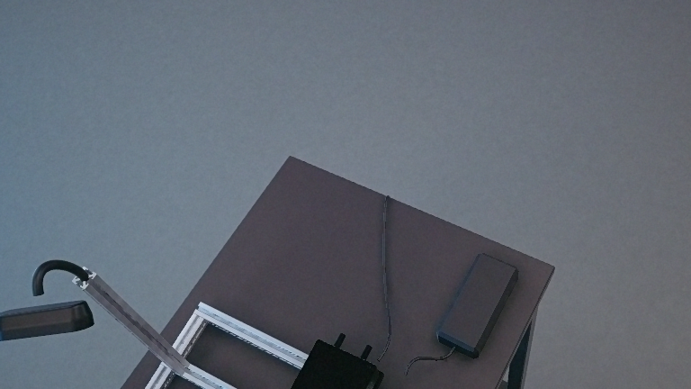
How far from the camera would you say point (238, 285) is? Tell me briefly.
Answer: Somewhere near 42.1 inches.
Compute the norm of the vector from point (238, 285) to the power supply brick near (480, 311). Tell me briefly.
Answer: 14.4 inches or so.
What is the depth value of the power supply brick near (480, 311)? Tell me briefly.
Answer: The depth is 37.4 inches.
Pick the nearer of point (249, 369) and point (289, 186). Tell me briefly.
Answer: Point (249, 369), it seems.
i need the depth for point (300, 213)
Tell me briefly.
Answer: Approximately 44.1 inches.
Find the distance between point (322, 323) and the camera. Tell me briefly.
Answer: Around 39.9 inches.
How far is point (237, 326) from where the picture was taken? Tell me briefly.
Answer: About 39.7 inches from the camera.
